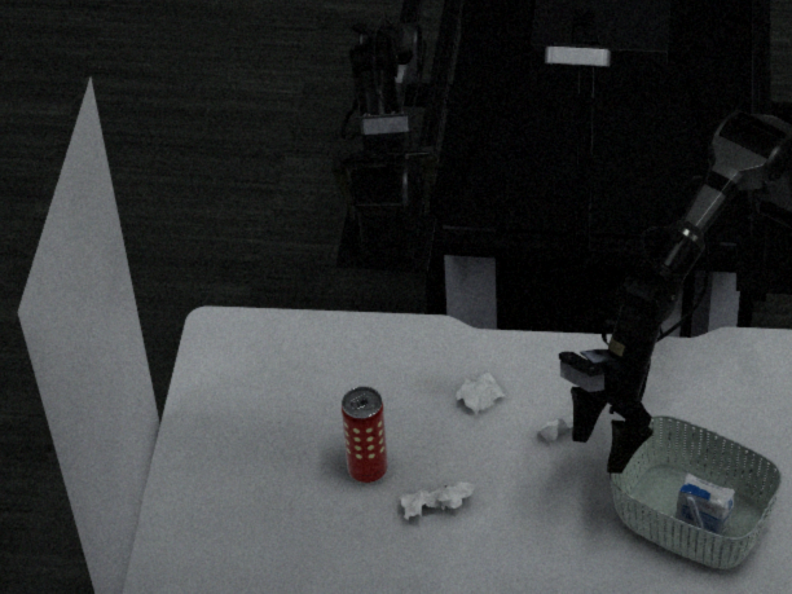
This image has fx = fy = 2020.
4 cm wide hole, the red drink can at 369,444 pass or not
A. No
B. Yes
A
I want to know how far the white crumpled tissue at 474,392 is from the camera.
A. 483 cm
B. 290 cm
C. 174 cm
B
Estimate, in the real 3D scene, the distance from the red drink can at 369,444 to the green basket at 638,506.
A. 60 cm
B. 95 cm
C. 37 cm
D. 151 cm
C
